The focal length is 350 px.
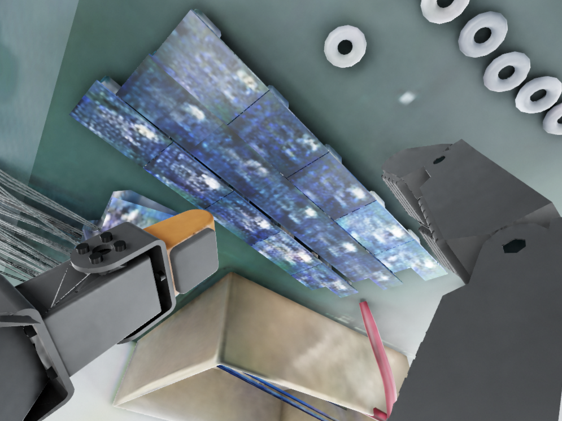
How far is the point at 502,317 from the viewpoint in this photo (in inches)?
2.07

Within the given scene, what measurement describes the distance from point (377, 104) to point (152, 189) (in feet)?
0.458

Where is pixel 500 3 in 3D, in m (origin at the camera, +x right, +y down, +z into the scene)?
(0.078, -0.074, 0.126)

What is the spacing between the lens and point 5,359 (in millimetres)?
96

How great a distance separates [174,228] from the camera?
0.140 meters

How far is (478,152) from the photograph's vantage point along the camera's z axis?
96mm

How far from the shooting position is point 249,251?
0.255m

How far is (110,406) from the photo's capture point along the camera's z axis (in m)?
0.366

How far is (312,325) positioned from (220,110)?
207mm

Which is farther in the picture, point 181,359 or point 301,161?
point 181,359

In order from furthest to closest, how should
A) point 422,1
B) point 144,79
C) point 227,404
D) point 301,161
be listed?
point 227,404, point 301,161, point 144,79, point 422,1

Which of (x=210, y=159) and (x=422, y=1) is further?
(x=210, y=159)

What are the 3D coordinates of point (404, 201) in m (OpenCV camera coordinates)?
(0.045, -0.003, 0.129)

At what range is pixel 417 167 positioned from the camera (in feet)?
0.384

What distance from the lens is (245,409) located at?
440 millimetres

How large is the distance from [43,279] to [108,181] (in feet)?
0.378

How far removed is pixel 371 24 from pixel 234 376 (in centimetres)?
43.5
